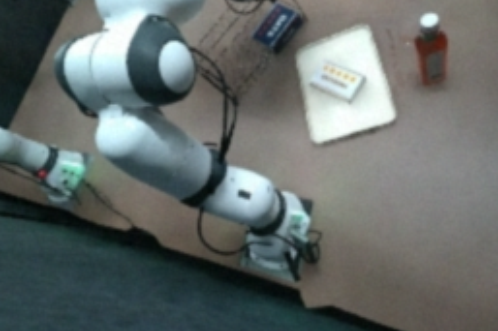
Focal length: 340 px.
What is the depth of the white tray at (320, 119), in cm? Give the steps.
Physical size ≈ 26.6 cm
Opposite edges: (302, 95), (383, 71)
Apparent size = √((383 − 302)² + (95 − 71)²) = 84 px
Distance = focal length × physical size ÷ apparent size = 340 × 26.6 ÷ 84 = 107.7 cm
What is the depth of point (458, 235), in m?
0.826
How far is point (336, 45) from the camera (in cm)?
116.0
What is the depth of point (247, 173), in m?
0.689
